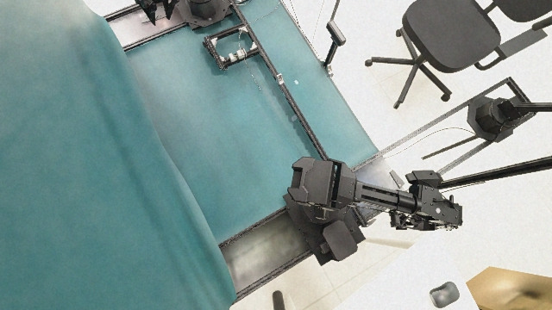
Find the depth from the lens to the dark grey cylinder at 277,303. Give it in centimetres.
About 145.6cm from the camera.
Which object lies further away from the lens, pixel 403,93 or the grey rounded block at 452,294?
That's pixel 403,93.
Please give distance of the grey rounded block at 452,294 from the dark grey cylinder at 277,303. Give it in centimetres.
It comes to 85.5cm.
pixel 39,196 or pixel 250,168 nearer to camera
I'd say pixel 39,196.
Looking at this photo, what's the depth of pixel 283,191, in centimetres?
Roughly 99.6cm from the viewpoint.
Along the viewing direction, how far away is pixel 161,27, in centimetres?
It's roughly 114.0cm from the lens.
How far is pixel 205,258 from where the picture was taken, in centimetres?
Close to 86.1cm.
